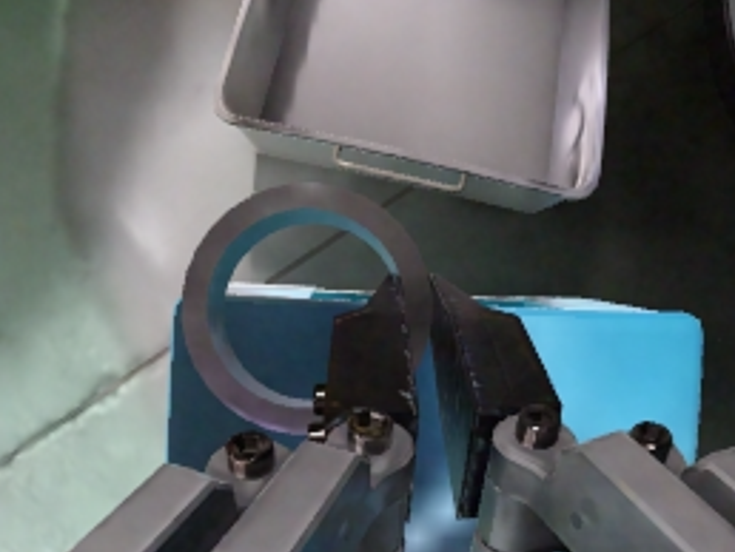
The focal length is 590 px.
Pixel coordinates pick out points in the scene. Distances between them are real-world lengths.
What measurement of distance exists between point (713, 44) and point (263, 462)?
0.61 meters

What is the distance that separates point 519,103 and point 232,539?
0.56 metres

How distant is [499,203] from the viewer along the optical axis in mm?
523

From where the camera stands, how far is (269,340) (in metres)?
0.27

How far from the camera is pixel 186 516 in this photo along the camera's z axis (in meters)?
0.04

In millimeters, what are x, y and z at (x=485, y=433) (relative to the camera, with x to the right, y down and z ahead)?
(15, 20, 73)

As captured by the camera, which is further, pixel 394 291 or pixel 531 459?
pixel 394 291

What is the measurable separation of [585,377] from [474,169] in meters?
0.21

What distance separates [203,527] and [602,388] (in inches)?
9.98

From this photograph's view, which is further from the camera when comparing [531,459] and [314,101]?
[314,101]

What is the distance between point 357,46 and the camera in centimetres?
54.8

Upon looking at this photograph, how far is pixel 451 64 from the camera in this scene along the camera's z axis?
1.793ft

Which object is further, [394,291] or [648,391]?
[648,391]

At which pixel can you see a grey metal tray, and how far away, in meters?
(471,118), 0.540 meters

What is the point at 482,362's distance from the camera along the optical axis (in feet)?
0.27

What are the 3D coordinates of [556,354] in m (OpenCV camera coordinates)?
(0.089, 0.037, 0.265)

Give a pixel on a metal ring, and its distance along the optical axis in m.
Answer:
(215, 263), 0.120 m

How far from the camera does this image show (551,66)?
54.7cm

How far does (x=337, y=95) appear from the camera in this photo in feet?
1.78
